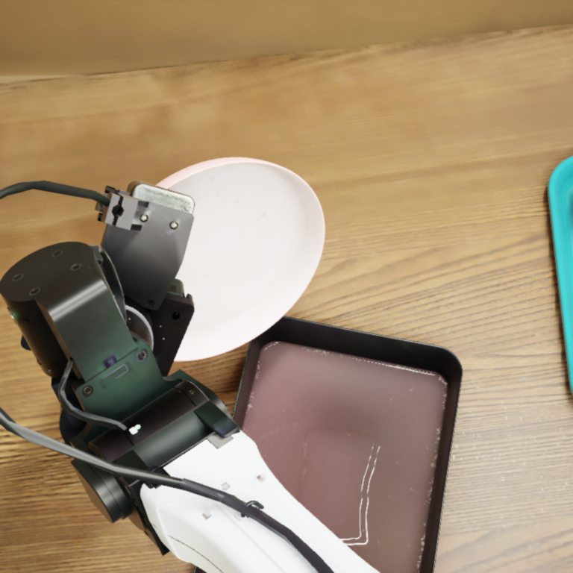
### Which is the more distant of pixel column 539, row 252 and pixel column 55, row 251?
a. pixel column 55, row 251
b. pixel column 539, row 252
b

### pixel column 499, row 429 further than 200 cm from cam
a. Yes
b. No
b

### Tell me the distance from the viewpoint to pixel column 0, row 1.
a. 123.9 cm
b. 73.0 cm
a

